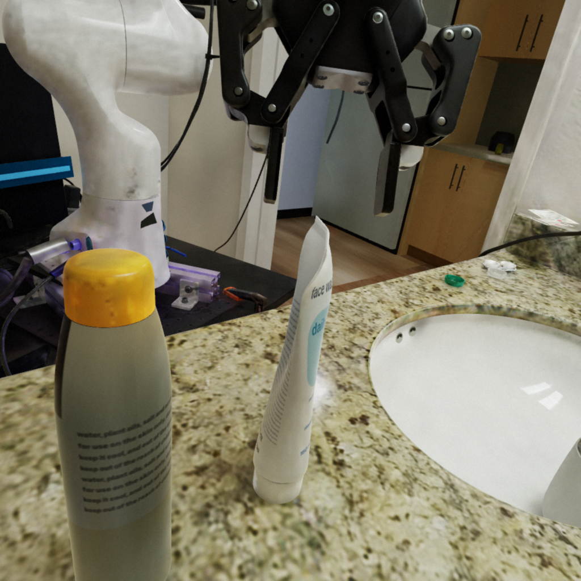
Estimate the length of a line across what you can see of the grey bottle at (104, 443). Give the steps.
True size ≈ 4.9 cm
Opposite edges: (57, 443), (171, 443)
Size in the image = 171 − 57 = 114 px
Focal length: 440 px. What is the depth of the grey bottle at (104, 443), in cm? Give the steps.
Depth = focal length × true size / size in the image = 440 × 4.9 / 114 = 18.9 cm
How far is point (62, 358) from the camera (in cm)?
17.1
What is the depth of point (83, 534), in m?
0.201
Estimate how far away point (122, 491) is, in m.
0.194
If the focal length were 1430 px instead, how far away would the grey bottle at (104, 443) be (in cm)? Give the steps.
Depth = focal length × true size / size in the image = 1430 × 4.9 / 114 = 61.5 cm
